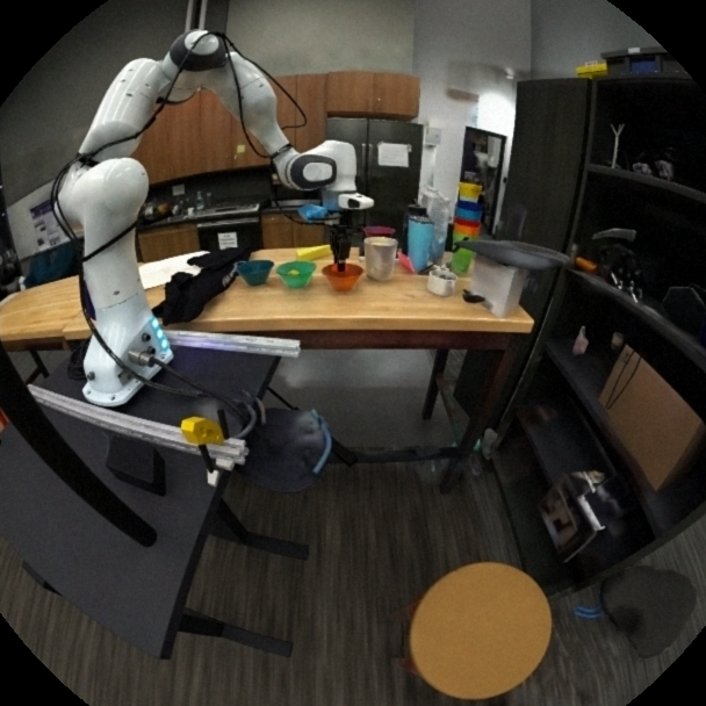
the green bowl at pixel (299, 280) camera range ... 0.83 metres
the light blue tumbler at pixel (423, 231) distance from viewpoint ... 0.91 metres
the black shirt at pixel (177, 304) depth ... 0.74 metres
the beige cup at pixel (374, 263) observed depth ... 0.87 metres
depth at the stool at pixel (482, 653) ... 0.35 metres
